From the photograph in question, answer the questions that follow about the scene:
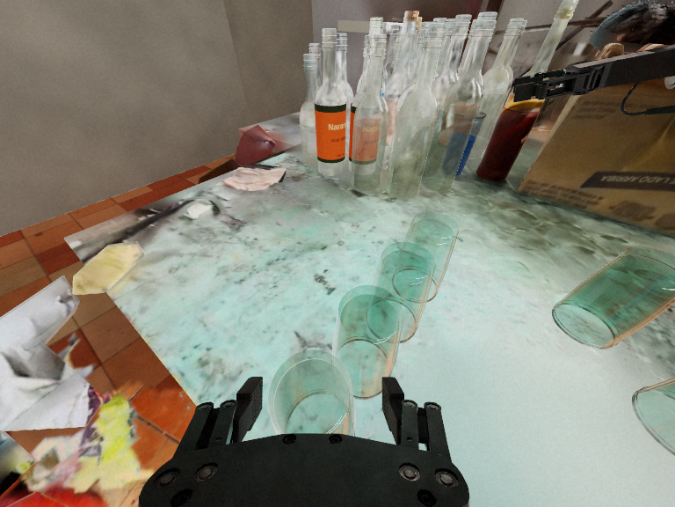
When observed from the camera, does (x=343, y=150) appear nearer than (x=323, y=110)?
No

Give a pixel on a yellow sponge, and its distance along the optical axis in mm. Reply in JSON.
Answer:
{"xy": [130, 253], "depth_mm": 362}

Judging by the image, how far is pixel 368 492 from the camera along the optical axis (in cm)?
6.4

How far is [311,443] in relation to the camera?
0.267 feet

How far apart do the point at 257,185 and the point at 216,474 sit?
55.1cm

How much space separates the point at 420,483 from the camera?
2.61 inches

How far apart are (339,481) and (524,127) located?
68.0cm

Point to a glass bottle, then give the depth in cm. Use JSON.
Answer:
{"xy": [455, 130], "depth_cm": 46.0}

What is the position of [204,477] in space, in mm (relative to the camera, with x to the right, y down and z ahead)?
(-39, 65, 69)

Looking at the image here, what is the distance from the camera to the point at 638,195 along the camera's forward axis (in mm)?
432

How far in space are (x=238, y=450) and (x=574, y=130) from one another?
0.66 metres

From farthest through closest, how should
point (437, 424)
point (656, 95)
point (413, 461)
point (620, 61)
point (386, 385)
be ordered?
point (656, 95), point (620, 61), point (386, 385), point (437, 424), point (413, 461)

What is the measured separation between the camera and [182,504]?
2.41 inches

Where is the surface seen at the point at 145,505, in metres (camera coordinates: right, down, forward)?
(-0.049, 0.064, 0.060)

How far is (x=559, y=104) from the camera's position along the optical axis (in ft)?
2.61

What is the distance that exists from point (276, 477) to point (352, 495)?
0.02 metres

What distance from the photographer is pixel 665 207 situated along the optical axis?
419 millimetres

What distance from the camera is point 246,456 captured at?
2.99 inches

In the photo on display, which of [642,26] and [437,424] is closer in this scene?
[437,424]
